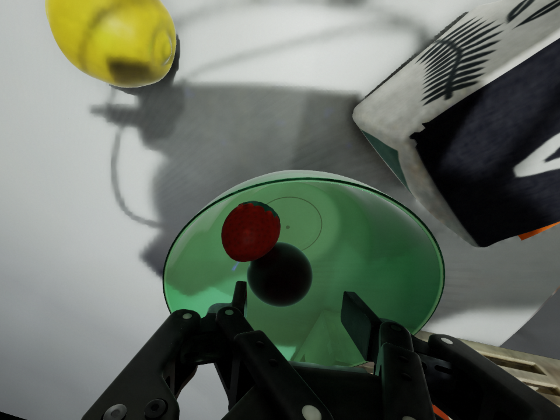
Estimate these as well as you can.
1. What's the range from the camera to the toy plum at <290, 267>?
17.5 cm
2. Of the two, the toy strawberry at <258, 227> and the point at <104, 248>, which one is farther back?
The point at <104, 248>
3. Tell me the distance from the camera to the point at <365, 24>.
14.7 cm
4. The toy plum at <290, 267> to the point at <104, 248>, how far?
18.8 cm
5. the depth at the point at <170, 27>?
11.5 cm
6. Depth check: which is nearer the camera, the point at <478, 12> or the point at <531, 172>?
The point at <531, 172>
